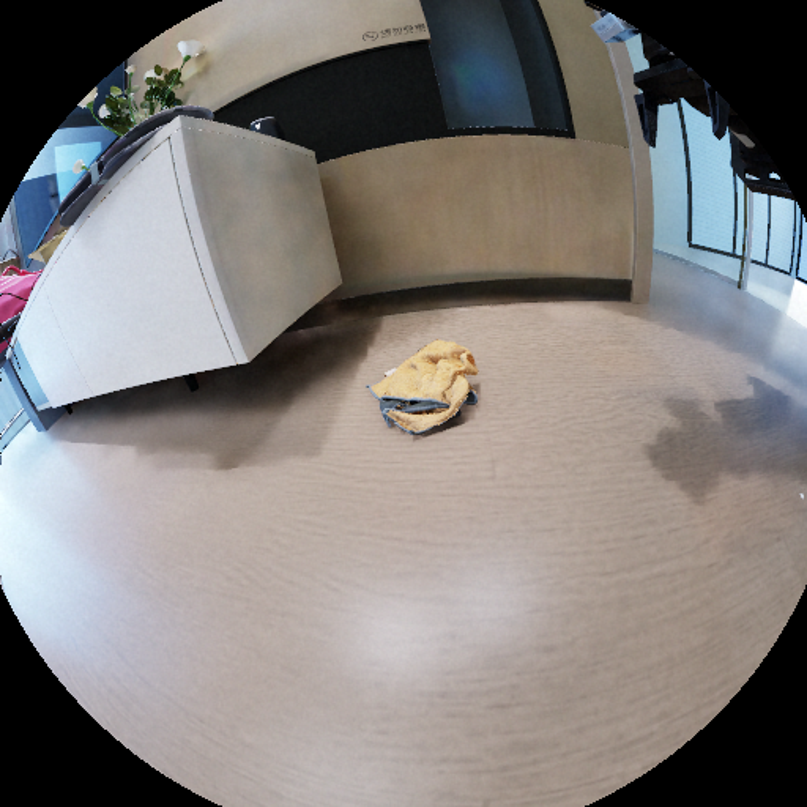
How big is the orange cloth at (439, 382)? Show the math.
True span ~ 13.2 cm
Endpoints: (383, 416), (474, 361)
Apparent span = sqrt((474 - 383)**2 + (416 - 361)**2) = 106 px
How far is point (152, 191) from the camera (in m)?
0.192
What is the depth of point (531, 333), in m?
0.494
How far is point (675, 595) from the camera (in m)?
0.125
